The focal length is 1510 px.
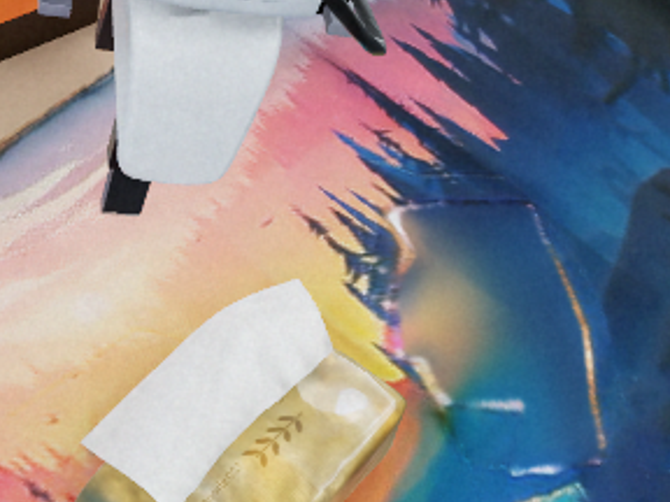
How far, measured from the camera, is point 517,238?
841mm

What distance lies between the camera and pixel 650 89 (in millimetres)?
942

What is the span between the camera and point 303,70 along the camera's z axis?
892 millimetres

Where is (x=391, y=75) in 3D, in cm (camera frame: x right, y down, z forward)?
(3.4, -10.5, 90.4)

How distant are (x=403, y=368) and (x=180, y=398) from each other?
5.81 inches

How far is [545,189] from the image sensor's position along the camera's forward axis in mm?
869

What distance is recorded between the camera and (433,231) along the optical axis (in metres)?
0.833

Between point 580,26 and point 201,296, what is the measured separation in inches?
13.41

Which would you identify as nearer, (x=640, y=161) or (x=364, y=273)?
(x=364, y=273)

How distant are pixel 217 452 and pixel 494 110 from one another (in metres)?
0.335

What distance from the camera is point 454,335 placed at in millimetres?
789

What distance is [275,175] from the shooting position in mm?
836

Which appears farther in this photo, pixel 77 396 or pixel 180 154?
pixel 77 396

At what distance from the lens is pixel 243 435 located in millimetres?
666

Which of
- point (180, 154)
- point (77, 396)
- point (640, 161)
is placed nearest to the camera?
point (180, 154)

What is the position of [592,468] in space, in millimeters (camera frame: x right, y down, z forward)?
(130, 110, 753)

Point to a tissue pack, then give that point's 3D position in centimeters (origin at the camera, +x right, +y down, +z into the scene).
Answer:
(182,479), at (-6.5, 9.8, 64.1)

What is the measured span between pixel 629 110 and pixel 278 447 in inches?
14.85
